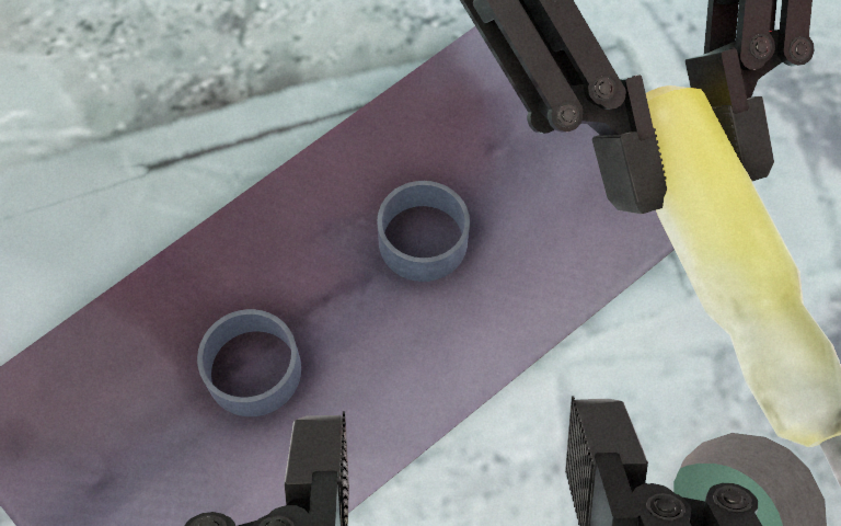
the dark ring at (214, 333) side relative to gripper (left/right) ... Left.
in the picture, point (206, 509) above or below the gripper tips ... Below.
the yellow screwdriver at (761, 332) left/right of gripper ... Right.
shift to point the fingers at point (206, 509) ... Left by 6.6 cm and down by 9.5 cm.
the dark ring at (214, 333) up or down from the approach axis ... Down.
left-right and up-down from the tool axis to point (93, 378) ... Left by 10.3 cm and down by 7.0 cm.
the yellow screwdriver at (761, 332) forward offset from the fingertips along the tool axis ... 3.7 cm.
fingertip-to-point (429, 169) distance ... 18.0 cm.
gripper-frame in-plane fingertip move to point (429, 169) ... Right by 0.4 cm and down by 2.8 cm.
